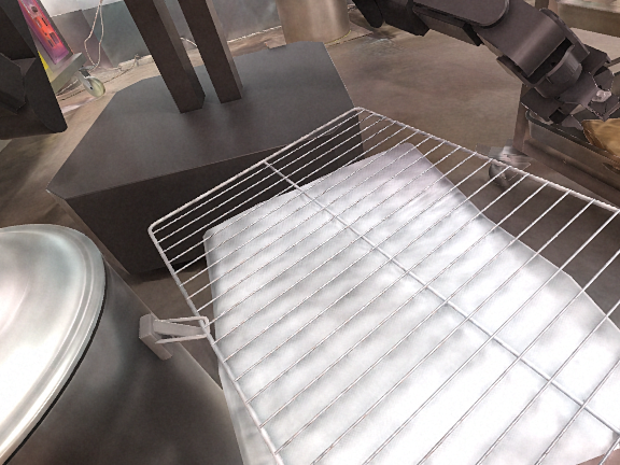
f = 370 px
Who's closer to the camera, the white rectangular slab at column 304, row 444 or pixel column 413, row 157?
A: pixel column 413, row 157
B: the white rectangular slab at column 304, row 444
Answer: B
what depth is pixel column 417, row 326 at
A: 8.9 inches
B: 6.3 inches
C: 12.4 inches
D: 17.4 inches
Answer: C
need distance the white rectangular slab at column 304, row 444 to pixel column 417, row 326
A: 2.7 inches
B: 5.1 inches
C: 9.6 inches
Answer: B
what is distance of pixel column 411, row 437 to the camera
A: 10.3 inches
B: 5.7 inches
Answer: A
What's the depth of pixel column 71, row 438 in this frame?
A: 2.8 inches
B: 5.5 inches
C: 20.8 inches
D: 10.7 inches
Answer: D
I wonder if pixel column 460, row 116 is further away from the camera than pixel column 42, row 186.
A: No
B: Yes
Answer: A
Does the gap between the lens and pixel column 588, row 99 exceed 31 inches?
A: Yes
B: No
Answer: B
